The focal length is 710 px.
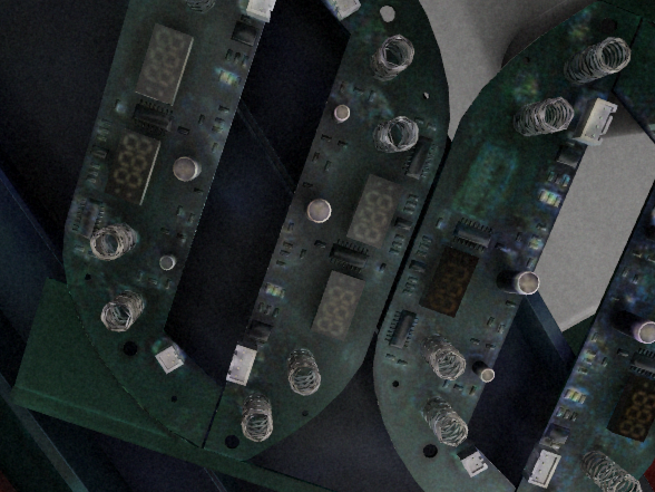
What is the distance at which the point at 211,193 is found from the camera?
238 mm

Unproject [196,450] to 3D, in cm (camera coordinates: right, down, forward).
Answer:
(-4.0, 6.3, 21.0)

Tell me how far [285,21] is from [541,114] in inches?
3.60

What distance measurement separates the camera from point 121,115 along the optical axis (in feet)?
0.65

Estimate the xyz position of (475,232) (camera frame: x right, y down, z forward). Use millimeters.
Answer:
(42, -3, 209)

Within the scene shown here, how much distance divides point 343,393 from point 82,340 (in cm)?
9.4

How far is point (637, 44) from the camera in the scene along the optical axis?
8.32 inches

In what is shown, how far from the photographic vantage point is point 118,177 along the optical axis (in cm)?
19.6

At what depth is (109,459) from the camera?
24.1cm

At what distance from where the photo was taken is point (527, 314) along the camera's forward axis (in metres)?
0.23

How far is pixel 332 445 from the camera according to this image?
249 millimetres

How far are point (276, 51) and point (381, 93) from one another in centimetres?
4.9

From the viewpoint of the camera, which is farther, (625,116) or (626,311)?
(625,116)

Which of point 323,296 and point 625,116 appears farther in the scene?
point 625,116

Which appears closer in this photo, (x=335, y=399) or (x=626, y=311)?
(x=626, y=311)

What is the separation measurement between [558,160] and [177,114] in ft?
0.36

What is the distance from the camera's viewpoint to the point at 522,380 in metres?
0.26
